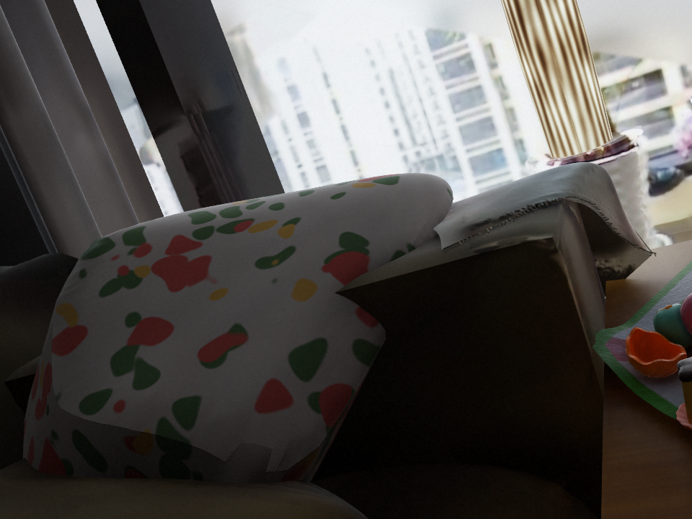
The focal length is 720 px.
**How far away from the viewer does the orange wavy-rimmed container at (x=641, y=346) sit?**
Looks like 524 mm.

**At what distance from the camera does point (x=57, y=363) appear?**
622 mm, roughly.

**Point (x=324, y=267) — depth?**
Depth: 616 mm.

**What distance is point (x=647, y=309) from the camera at?**
Depth: 620 mm.

**Guess how far point (x=63, y=422) is from the lens.**
Its depth is about 590 mm.

**depth of point (x=373, y=327)**
Roughly 584 mm from the viewpoint.

